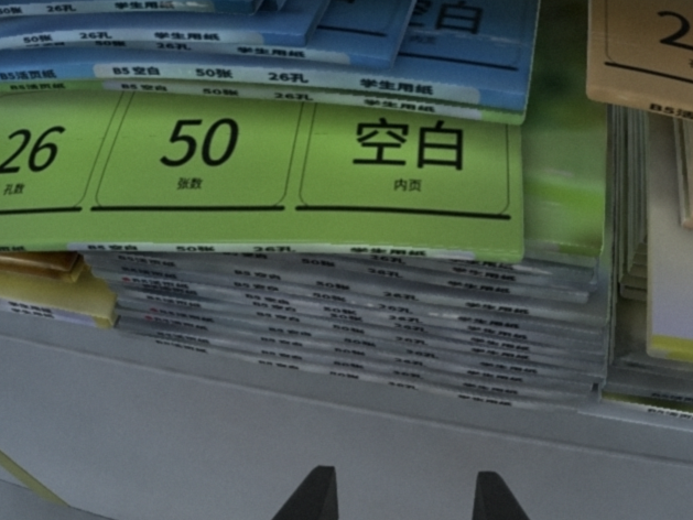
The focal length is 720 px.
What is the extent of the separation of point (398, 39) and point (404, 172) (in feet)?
0.129

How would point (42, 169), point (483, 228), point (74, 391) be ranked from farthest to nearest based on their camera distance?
point (74, 391)
point (42, 169)
point (483, 228)

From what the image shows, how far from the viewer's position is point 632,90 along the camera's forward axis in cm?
16.1

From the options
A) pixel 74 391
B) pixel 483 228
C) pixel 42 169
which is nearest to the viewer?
pixel 483 228

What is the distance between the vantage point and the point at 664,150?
0.212 meters

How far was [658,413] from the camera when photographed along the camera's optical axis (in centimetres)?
24.1

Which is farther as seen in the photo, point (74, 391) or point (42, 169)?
point (74, 391)

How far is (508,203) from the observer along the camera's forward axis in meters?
0.190

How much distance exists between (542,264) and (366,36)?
83 mm

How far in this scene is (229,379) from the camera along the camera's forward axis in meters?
0.295

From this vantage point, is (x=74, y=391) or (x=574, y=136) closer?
(x=574, y=136)

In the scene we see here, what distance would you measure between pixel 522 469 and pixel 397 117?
6.54 inches

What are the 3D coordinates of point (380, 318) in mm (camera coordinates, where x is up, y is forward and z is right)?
(-19, 238, 11)

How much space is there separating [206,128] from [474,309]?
10.0 centimetres

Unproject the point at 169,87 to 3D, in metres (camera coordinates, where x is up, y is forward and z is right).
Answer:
(0.054, 0.216, -0.055)

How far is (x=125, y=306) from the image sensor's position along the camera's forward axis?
268 millimetres

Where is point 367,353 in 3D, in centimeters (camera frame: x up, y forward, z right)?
(-3.3, 25.1, 0.7)

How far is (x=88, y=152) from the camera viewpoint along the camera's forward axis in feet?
0.698

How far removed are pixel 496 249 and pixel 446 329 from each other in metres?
0.056

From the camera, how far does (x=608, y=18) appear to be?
0.592ft

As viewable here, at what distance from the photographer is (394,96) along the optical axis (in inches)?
7.97

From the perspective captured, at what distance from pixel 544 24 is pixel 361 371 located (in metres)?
0.144

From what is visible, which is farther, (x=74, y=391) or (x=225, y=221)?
(x=74, y=391)
